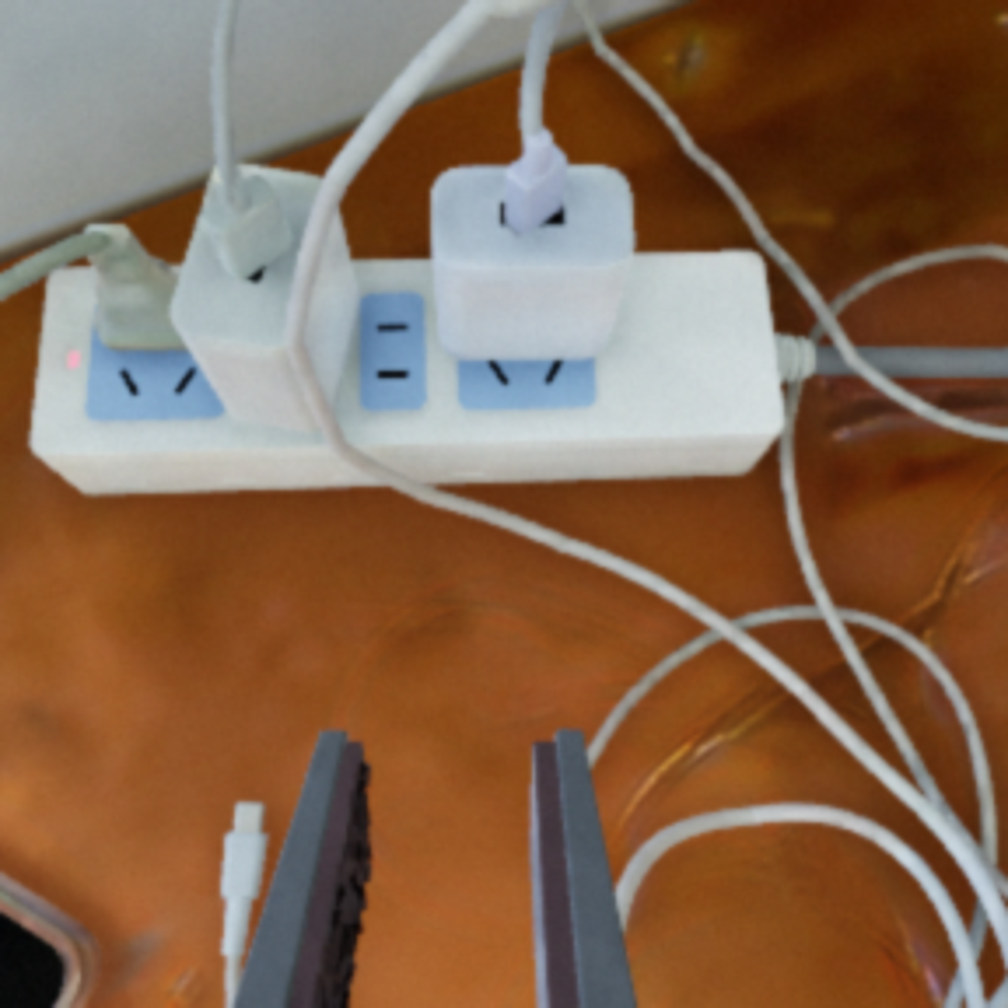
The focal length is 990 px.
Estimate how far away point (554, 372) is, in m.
0.241
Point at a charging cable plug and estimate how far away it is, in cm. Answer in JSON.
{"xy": [243, 834], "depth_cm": 23.4}
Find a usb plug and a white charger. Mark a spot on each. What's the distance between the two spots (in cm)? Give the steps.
Usb plug: at (267, 236), depth ~ 18.9 cm
White charger: at (505, 299), depth ~ 21.1 cm
Offset across the image ~ 4.7 cm
Depth offset = 21.1 - 18.9 = 2.2 cm
Total distance = sqrt(offset across the image**2 + depth offset**2) = sqrt(4.7**2 + 2.2**2) = 5.2 cm
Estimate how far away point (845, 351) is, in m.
0.250
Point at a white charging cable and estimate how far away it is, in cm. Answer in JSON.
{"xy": [530, 85], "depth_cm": 17.5}
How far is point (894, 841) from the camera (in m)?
0.231
